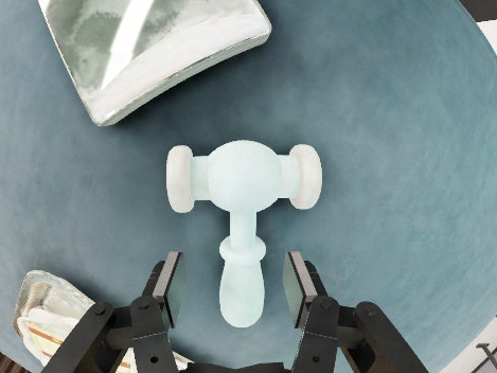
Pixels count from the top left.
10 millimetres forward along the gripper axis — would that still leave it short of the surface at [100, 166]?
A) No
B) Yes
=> B)
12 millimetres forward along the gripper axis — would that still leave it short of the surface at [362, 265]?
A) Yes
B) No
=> A)
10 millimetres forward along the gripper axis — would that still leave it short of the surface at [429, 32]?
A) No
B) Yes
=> B)
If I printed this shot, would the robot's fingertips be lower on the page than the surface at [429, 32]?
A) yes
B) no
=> A)
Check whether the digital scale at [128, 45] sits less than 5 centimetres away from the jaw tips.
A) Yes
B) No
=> B)
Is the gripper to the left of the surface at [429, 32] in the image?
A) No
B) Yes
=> B)
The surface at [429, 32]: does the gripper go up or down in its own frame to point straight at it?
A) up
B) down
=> A)
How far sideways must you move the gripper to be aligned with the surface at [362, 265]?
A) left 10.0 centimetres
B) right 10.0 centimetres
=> B)
